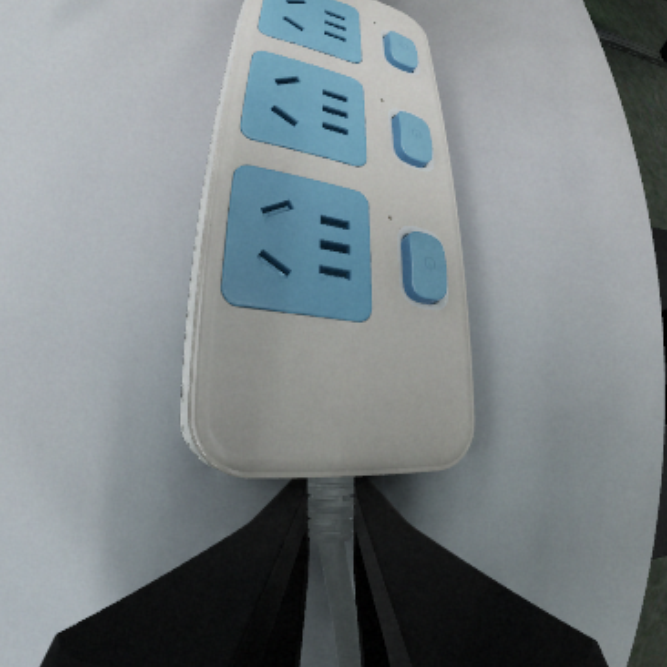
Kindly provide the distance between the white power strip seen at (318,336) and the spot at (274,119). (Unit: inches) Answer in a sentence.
distance from the white power strip seen at (318,336) to the spot at (274,119) is roughly 2.2 inches

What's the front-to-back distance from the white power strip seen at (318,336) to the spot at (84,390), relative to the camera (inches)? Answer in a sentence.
Taking the white power strip seen at (318,336) as the reference, the spot at (84,390) is farther away by 2.2 inches.

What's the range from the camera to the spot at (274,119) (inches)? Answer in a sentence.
Along the camera's viewing axis, the spot at (274,119) is 3.9 inches out.

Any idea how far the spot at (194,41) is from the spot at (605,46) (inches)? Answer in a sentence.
Measured point to point, the spot at (194,41) and the spot at (605,46) are 63.2 inches apart.

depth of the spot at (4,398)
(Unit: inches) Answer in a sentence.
In this image, the depth of the spot at (4,398) is roughly 5.9 inches.

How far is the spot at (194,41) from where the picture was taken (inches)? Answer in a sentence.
The distance from the camera to the spot at (194,41) comes out to 7.5 inches.

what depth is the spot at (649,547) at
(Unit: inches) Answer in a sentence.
The camera sees the spot at (649,547) at a depth of 5.0 inches.

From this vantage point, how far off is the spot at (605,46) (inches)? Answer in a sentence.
Measured from the camera, the spot at (605,46) is 43.1 inches away.

